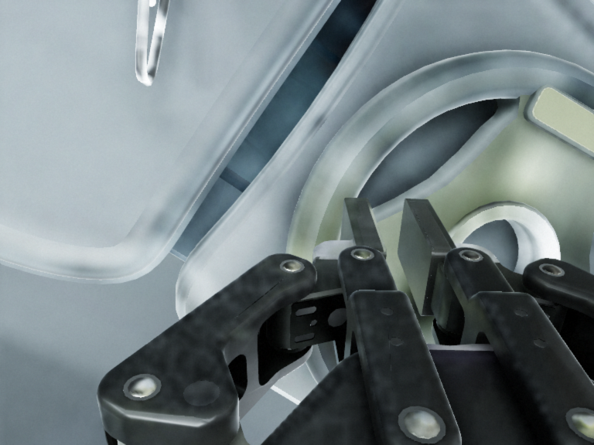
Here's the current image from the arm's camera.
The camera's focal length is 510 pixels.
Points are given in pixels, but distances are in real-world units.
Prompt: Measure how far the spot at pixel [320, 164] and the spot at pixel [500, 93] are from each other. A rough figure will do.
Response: Around 3in.

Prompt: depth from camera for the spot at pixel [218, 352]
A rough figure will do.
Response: Around 4in.

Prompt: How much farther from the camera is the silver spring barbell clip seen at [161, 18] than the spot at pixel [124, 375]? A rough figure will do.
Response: Around 4in.

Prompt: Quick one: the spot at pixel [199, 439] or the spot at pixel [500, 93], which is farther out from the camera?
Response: The spot at pixel [500, 93].

